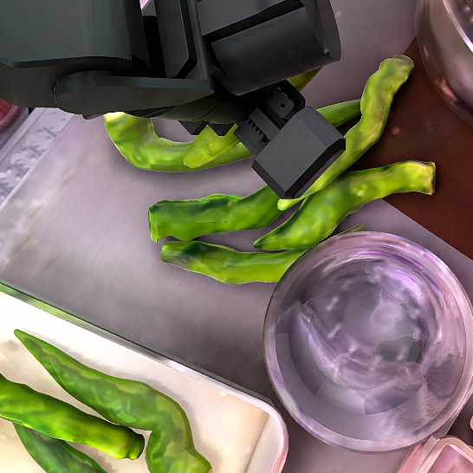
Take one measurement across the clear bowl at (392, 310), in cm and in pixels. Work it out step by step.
Physical span ≈ 19.0 cm
Edges: (370, 231), (370, 454)
Span in pixels = 454 - 231 = 223 px
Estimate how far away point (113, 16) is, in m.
0.266
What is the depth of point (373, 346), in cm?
58.4
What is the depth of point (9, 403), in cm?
52.1
